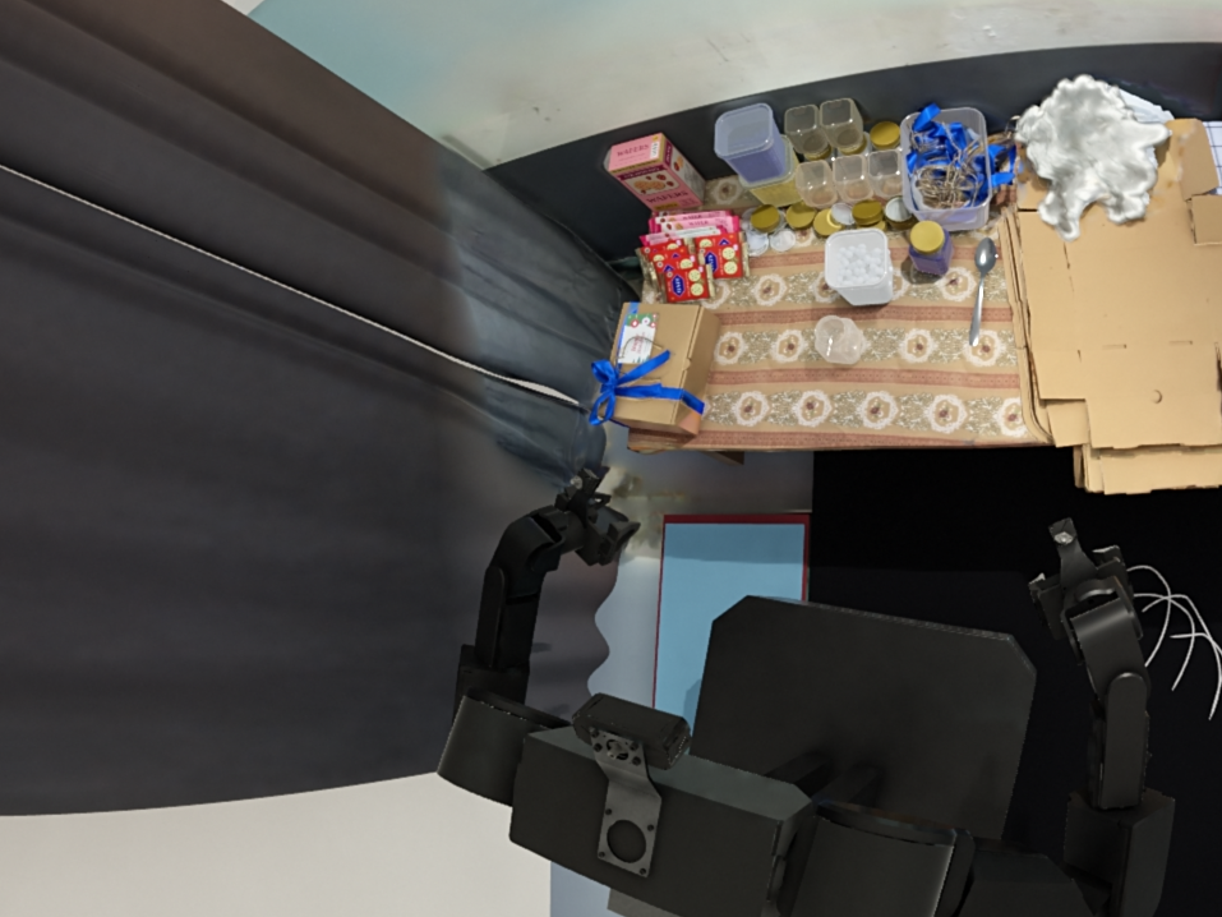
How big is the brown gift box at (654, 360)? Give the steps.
Physical size: about 23.1 cm
Edges: (647, 428), (660, 304)
Size in pixels = sqrt((660 - 647)^2 + (428 - 304)^2) = 125 px
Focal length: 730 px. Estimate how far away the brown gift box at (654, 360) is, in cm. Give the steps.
Depth = focal length * physical size / size in pixels = 730 * 23.1 / 125 = 134.9 cm
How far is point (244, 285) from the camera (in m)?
0.90
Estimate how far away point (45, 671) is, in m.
0.62
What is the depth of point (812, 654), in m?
1.28
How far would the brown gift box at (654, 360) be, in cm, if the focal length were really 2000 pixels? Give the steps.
Depth = focal length * physical size / size in pixels = 2000 * 23.1 / 125 = 369.6 cm
